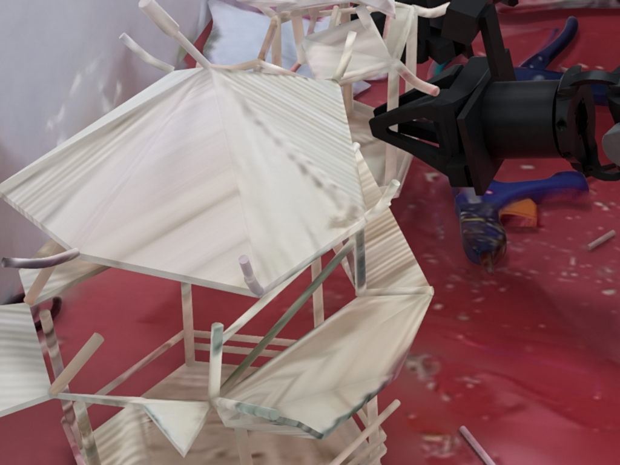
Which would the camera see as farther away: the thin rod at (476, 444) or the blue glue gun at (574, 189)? Probably the blue glue gun.
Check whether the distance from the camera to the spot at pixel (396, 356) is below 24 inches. No.
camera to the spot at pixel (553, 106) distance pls I'd say 43.6 inches.
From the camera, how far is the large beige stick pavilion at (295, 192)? 35.0 inches, roughly.
